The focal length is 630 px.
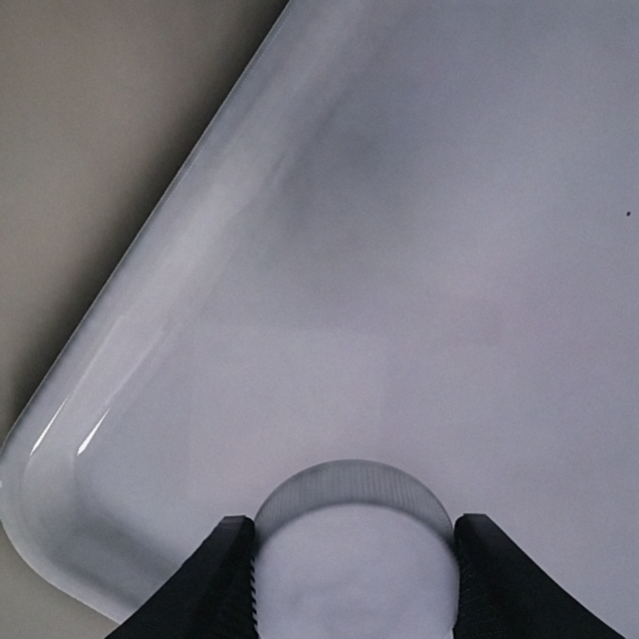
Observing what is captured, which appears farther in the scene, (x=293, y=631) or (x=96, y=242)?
(x=96, y=242)

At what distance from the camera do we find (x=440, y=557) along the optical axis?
109 millimetres

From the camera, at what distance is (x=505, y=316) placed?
0.158 meters

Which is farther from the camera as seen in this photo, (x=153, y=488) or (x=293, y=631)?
(x=153, y=488)

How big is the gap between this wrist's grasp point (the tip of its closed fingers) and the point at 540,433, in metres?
0.072

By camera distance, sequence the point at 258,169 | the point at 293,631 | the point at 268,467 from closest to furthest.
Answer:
the point at 293,631 → the point at 258,169 → the point at 268,467

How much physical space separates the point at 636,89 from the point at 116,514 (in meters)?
0.169

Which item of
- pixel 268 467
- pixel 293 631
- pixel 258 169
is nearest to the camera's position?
pixel 293 631

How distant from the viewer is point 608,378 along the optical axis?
6.41 inches

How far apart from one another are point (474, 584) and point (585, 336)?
0.083m

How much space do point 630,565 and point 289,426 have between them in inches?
4.12

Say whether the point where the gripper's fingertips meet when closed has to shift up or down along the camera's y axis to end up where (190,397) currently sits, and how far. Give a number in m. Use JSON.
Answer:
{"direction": "up", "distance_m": 0.024}

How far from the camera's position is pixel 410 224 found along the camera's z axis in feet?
0.501

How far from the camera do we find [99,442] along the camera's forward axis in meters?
0.166

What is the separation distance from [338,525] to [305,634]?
0.077ft

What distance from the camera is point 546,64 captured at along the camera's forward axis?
14.4cm

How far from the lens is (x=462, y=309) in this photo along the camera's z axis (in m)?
0.158

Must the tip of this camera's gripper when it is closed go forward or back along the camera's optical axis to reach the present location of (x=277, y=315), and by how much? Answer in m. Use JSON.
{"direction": "forward", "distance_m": 0.039}

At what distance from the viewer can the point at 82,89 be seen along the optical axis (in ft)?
0.485

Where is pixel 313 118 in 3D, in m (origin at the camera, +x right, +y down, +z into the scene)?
(-0.002, -0.047, 0.146)

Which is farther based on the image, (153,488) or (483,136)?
(153,488)

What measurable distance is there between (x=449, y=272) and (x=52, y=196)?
0.099m

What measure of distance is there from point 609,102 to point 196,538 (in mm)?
153

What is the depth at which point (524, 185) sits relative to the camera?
15.1 cm

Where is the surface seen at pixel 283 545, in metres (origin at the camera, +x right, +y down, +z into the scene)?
(-0.006, 0.039, 0.109)

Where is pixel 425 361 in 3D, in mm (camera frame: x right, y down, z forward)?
(27, 11, 161)

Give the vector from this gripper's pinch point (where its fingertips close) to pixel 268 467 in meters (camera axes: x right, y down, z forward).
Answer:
(-0.020, -0.005, 0.049)
